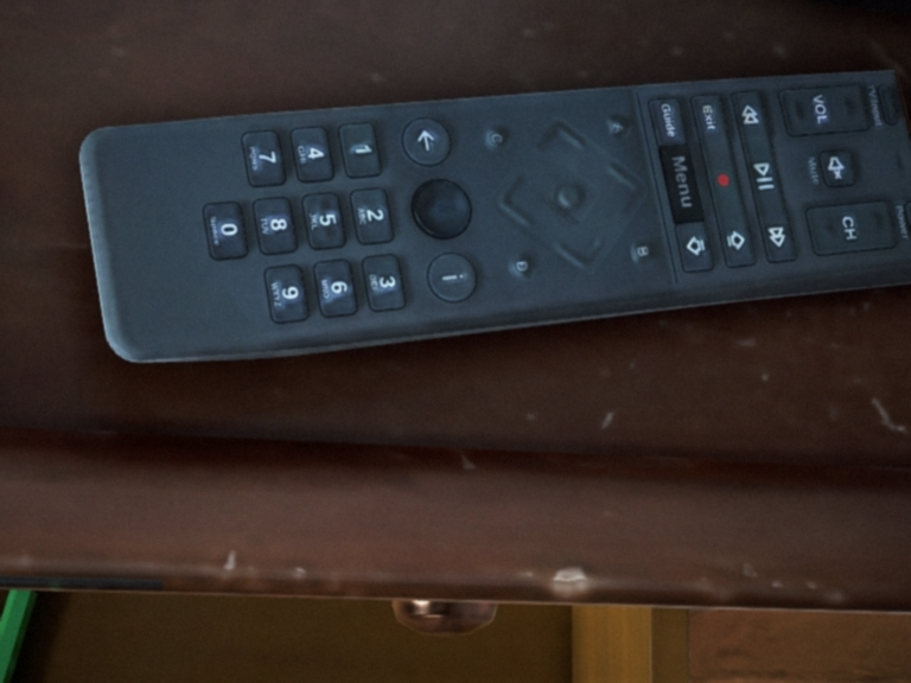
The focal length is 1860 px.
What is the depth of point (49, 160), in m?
0.366
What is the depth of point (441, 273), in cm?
35.3
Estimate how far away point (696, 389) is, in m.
0.386
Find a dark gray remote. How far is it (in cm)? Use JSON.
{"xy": [457, 196], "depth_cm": 35.8}
